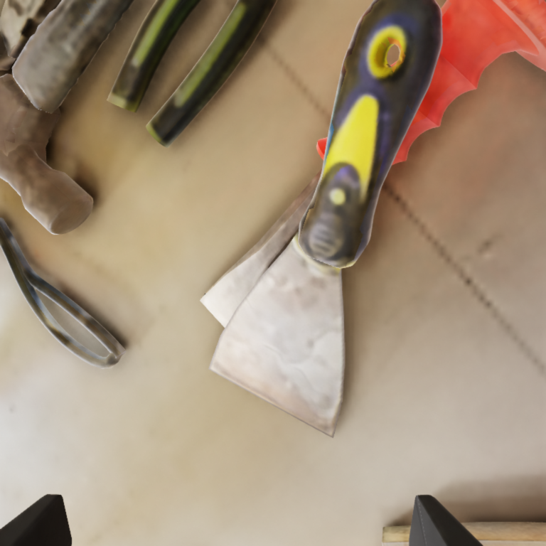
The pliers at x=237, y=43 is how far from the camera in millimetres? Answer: 239 millimetres
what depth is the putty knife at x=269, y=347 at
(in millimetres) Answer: 258 millimetres
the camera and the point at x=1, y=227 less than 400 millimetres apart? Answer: Yep
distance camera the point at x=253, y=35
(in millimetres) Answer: 241 millimetres
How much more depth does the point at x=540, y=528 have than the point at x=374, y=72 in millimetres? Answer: 61 millimetres
